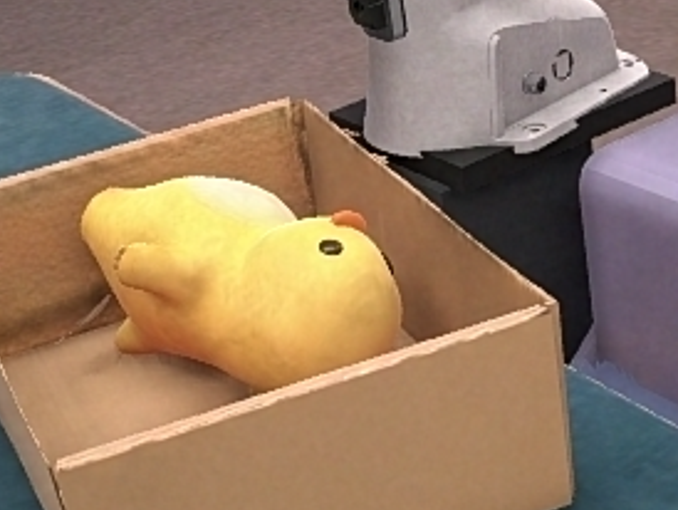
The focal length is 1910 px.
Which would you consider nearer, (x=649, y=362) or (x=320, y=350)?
(x=320, y=350)

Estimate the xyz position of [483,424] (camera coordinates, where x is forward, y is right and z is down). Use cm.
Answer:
(94.6, 7.1, 8.3)

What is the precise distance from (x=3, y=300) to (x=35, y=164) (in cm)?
33.1

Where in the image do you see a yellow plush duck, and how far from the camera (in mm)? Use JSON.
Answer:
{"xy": [164, 248], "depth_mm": 1094}

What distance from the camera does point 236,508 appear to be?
91.2 cm

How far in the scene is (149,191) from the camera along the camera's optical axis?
1.14 metres

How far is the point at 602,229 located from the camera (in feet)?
4.30

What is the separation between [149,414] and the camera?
3.698 ft

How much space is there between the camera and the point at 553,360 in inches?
37.32

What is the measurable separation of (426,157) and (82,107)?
1.242ft

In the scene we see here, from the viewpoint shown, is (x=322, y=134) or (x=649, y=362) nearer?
(x=322, y=134)

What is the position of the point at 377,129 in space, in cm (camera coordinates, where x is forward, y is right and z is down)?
(141.1, 2.8, -9.2)

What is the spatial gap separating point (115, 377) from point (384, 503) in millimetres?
286

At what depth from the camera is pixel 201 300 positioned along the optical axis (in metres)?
1.10

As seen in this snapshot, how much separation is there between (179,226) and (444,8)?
333mm

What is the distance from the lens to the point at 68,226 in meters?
1.21

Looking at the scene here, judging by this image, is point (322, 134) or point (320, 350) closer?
point (320, 350)

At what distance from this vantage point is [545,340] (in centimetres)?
94.2
